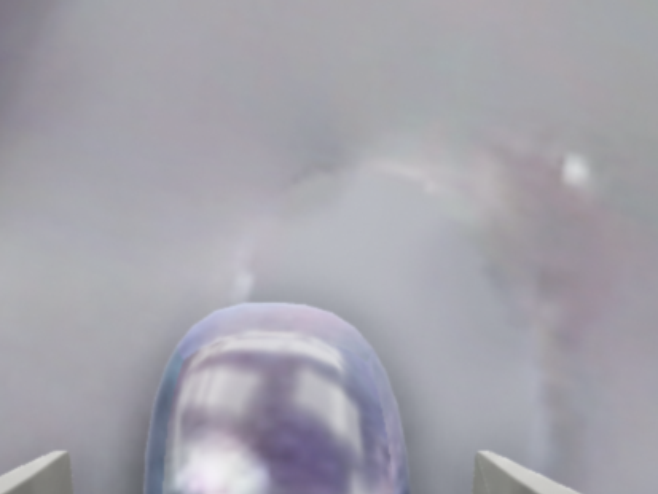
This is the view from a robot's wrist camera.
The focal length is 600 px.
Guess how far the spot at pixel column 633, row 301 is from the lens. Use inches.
5.8 in
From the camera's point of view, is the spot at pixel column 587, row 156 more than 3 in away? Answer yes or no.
Yes
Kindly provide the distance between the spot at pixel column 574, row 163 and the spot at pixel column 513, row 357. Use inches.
2.1 in
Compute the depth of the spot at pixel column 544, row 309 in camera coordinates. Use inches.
5.7 in
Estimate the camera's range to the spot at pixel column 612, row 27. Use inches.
6.6 in
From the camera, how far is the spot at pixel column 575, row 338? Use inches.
5.7 in
